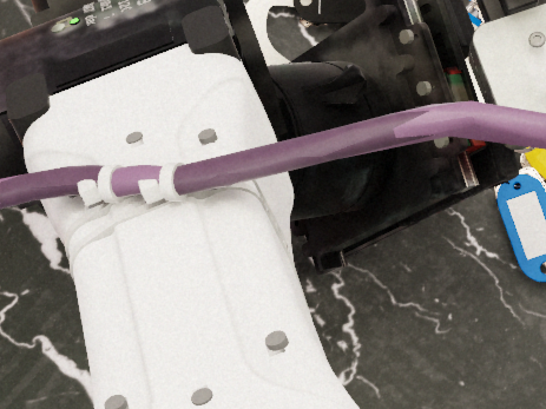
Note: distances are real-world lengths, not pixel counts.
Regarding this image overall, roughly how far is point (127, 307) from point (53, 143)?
0.251 ft

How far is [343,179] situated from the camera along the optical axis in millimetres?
557

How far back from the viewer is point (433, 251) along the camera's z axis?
2.258 ft

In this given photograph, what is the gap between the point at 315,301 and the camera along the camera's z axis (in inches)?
27.10

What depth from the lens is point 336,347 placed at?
683mm

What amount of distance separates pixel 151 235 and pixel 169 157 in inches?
1.19

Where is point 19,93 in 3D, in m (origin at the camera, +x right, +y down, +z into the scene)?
(-0.068, -0.030, 0.425)

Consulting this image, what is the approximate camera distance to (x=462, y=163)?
560 mm

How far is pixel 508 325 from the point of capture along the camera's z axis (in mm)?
678

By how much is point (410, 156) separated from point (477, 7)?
0.539ft

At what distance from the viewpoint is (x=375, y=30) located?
0.571m

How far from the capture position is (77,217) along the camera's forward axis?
37.6 cm

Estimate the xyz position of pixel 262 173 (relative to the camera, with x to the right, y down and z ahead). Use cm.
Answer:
(-0.2, -0.7, 34.9)

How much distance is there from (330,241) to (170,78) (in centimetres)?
20.4

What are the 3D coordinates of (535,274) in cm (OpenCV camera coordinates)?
(11.4, 3.0, 67.7)

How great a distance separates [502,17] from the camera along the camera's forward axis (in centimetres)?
52.5

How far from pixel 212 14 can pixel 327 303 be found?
0.281m
